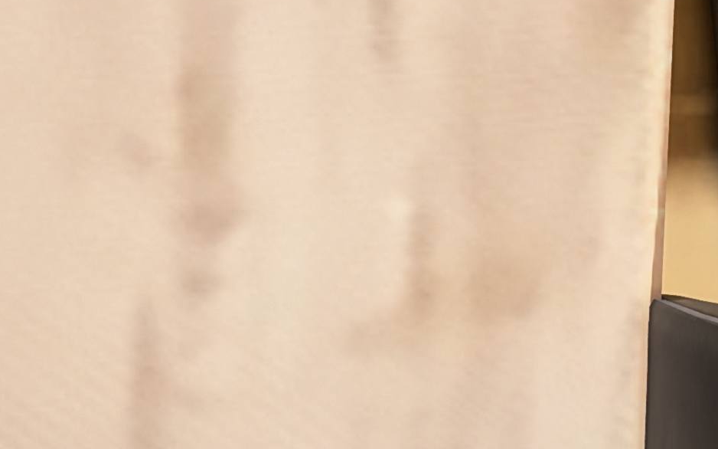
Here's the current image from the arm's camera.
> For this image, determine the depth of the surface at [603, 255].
8.5cm.
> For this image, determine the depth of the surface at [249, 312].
8.7cm.
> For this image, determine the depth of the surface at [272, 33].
8.4cm.
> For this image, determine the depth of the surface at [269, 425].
8.9cm.
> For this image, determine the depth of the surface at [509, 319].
8.6cm.
